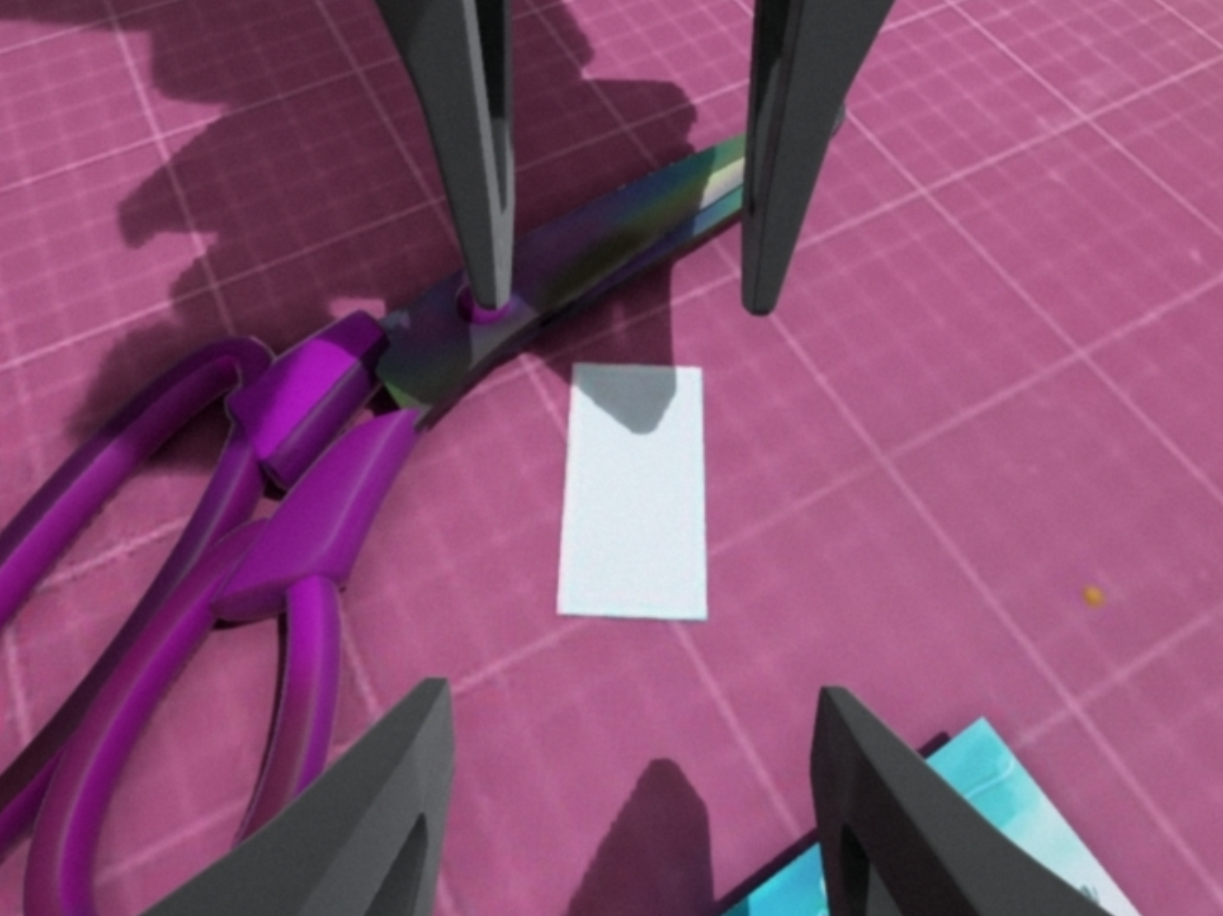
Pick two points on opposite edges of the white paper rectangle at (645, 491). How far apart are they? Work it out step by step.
Real size ~ 2.5 cm
Endpoints: (565, 488), (704, 494)
Apparent size = sqrt((704 - 565)**2 + (494 - 488)**2) = 139 px
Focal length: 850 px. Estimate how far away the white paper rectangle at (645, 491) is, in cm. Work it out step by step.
Depth = focal length * real size / apparent size = 850 * 2.5 / 139 = 15.3 cm
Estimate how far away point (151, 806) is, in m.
0.129
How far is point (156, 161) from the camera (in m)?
0.198
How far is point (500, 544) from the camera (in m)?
0.151
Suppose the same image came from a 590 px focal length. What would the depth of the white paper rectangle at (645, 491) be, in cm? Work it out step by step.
Depth = focal length * real size / apparent size = 590 * 2.5 / 139 = 10.6 cm
